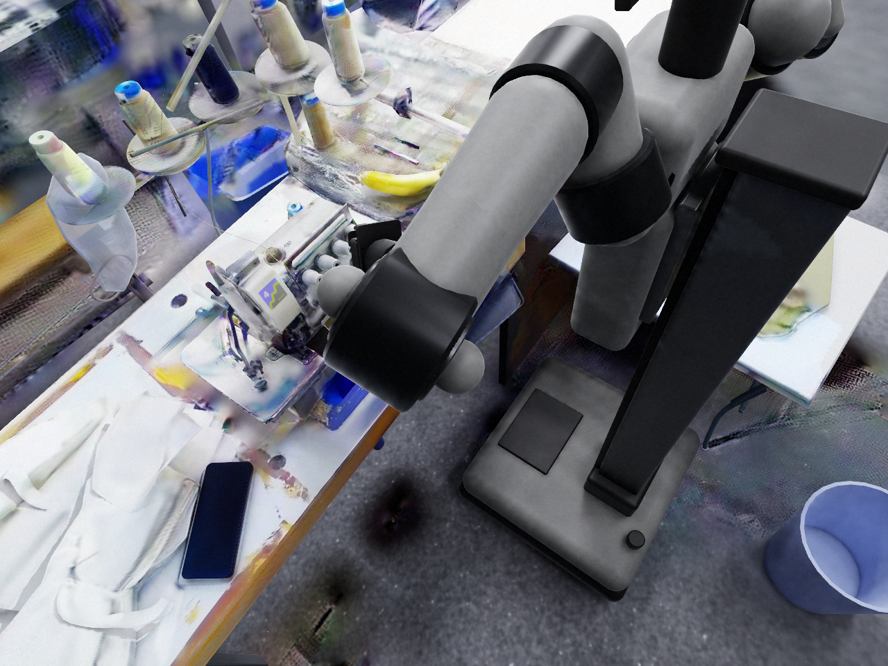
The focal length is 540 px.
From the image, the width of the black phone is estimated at 7.7 cm.
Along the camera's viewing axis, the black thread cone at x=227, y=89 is 95.0 cm out.
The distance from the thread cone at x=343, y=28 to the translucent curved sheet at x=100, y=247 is 51.8 cm.
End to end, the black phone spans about 16.9 cm.
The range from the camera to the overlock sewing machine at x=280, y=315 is 76.8 cm.
